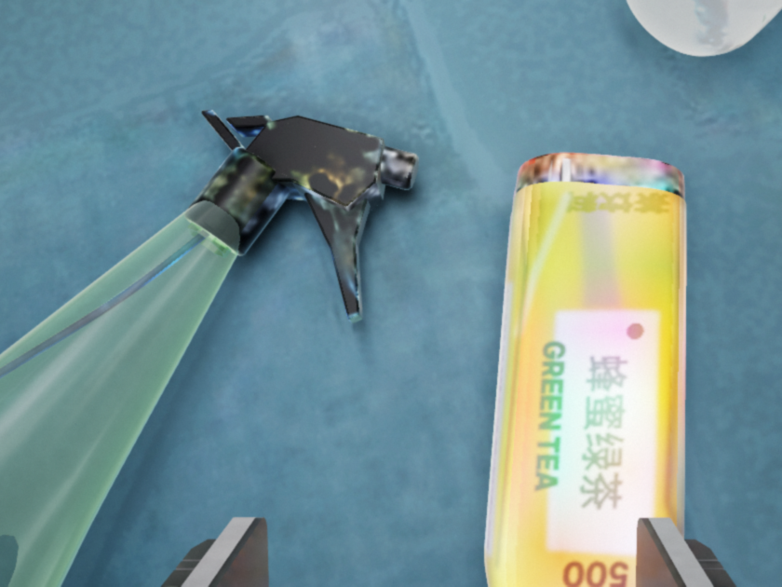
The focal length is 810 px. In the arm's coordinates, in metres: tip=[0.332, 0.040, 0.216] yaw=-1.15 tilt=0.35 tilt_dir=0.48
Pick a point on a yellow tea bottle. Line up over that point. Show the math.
Yellow tea bottle: pixel (592, 308)
Where the gripper would land: (465, 527)
Gap right in the picture ~ 0.043 m
Gap up in the picture ~ 0.071 m
Picture right, in the arm's axes = (cos(yaw), sin(yaw)) = (cos(-1.15), sin(-1.15)) = (0.408, -0.913)
Picture up, in the arm's axes = (-sin(yaw), cos(yaw)) = (0.913, 0.408)
Move = gap right * picture right + gap up * picture up = 0.043 * (0.408, -0.913) + 0.071 * (0.913, 0.408) = (0.082, -0.010) m
Goal = tip + move = (0.332, 0.040) + (0.082, -0.010) = (0.414, 0.030) m
Distance to move = sqrt(0.082**2 + (-0.010)**2) = 0.083 m
Already lined up (within 0.02 m)? 0.083 >= 0.02, so no
